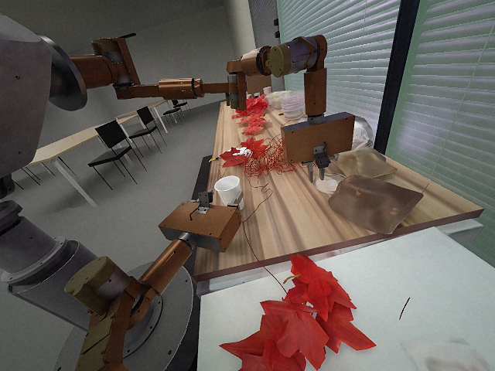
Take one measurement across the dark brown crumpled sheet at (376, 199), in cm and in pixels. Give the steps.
Real size ≈ 11.1 cm
Edges: (371, 231), (380, 179)
Size in the image = √((380 - 371)² + (231 - 179)²) = 53 px
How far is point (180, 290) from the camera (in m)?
0.79
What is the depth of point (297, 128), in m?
0.39
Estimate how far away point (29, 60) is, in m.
0.31
